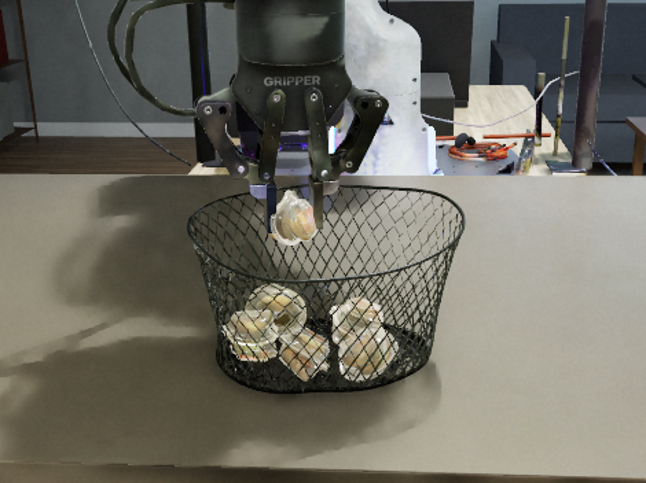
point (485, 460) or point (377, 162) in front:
Point (485, 460)
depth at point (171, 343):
66 cm
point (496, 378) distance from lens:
60 cm
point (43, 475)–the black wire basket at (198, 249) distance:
17 cm
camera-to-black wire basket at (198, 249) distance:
55 cm
